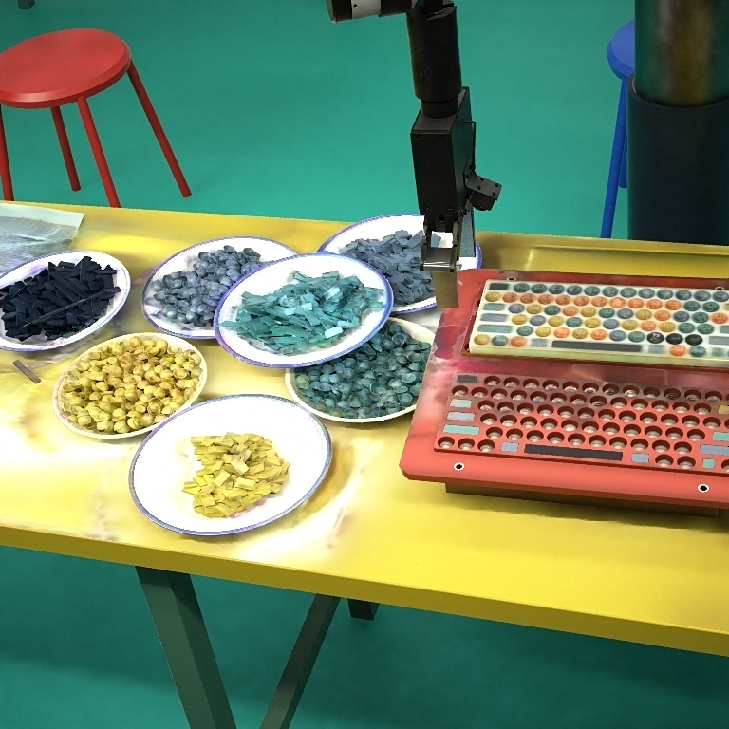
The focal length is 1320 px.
**Question:** Say which is nearer to the lens: pixel 308,268 or the keyboard at 634,319.
**Answer:** The keyboard at 634,319

**Question:** How long would a straight line from pixel 586,479 to the keyboard at 634,319 be?
**Answer:** Approximately 0.23 m

**Question:** Which of pixel 311,387 and pixel 386,624 is at the front, depth-wise?
**Answer:** Pixel 311,387

**Question:** Which one's nearer, pixel 72,625 or pixel 586,479?
**Answer:** Pixel 586,479

**Question:** What's the distance to pixel 416,174 from the camera position?
**Answer:** Approximately 1.29 m

**Question:** Find the depth of pixel 257,393.
**Answer:** Approximately 1.53 m

